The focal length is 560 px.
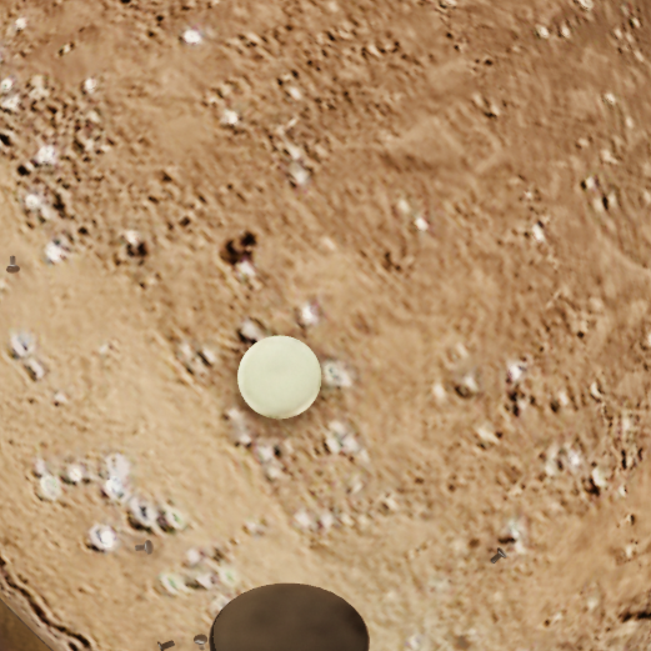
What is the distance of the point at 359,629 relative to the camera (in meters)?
0.08

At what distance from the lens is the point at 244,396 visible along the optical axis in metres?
0.23

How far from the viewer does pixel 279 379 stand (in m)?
0.23

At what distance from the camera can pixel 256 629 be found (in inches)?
3.18

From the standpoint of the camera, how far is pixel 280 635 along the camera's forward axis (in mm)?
80

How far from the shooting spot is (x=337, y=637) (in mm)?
80

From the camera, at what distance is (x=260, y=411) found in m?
0.23

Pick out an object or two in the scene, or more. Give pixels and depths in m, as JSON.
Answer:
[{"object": "round pale green disk", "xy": [280, 392], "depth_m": 0.231}]
